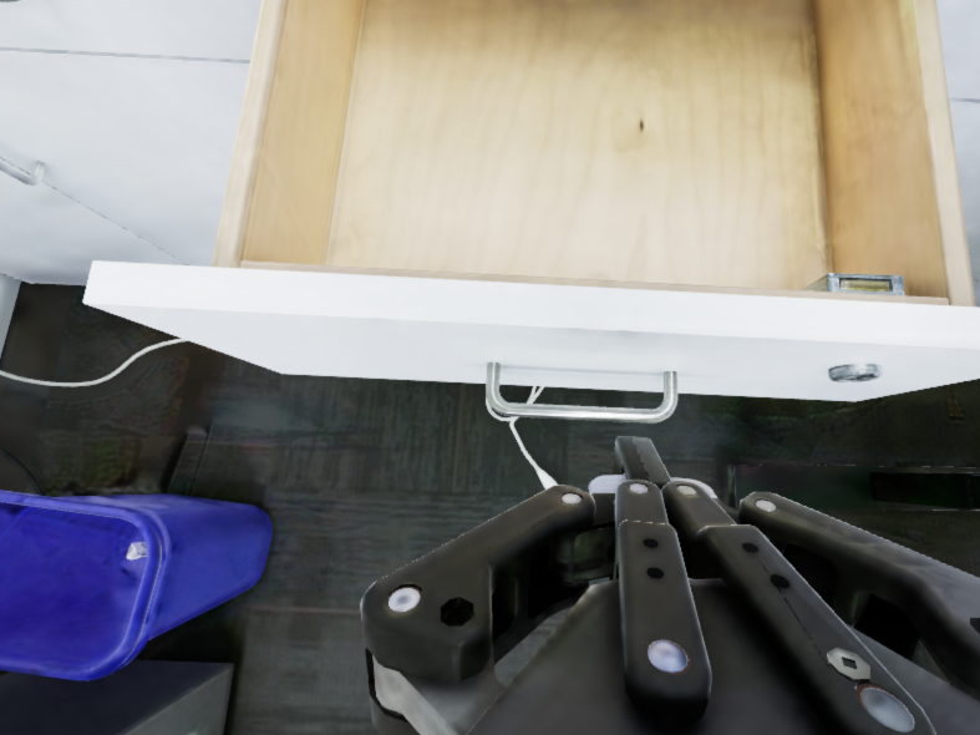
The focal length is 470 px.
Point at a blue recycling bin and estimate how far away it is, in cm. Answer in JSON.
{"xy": [31, 577], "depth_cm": 73.8}
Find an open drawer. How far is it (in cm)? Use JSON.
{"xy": [527, 120], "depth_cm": 32.9}
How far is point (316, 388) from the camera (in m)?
0.985
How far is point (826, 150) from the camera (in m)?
0.327
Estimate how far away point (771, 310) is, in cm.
19.5
